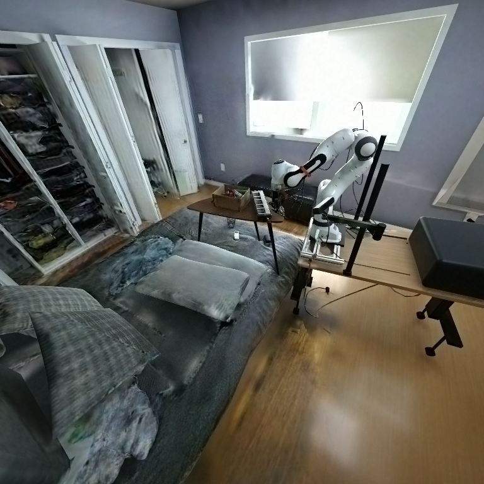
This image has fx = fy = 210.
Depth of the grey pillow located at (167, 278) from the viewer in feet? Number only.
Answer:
4.6
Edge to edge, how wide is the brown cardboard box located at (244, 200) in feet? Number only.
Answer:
1.0
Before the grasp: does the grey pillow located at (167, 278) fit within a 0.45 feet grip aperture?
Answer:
no
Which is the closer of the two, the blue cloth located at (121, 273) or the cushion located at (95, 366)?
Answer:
cushion
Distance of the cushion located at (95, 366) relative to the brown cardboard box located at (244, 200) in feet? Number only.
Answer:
4.2
